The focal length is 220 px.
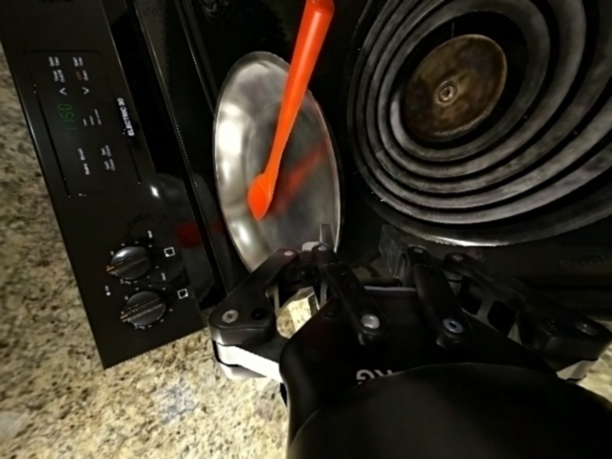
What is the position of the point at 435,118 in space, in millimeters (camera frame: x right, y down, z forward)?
(95, -81, 163)

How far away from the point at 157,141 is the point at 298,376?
18.14 inches

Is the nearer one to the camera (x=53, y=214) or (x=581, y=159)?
(x=581, y=159)

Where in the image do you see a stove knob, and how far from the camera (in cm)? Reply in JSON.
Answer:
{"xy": [124, 267], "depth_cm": 32.1}

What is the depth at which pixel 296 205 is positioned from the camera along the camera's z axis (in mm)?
312

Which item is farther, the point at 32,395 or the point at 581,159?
the point at 32,395

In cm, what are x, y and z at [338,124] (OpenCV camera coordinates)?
(3.6, -11.6, 24.7)

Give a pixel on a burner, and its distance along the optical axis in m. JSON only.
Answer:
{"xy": [443, 86], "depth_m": 0.156}

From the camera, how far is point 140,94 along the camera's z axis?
15.25 inches

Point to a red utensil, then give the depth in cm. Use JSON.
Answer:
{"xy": [305, 60], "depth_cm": 15.8}

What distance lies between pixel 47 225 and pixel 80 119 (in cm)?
18.0

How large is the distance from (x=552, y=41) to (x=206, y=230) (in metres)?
0.48

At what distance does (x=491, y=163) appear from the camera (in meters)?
0.14

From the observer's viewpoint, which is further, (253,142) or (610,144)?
(253,142)

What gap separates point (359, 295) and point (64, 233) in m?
0.44

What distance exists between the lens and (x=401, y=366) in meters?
0.06

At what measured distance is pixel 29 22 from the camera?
339mm

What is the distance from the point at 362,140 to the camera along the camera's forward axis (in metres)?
0.21

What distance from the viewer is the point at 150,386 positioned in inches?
15.56

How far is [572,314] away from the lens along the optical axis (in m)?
0.08
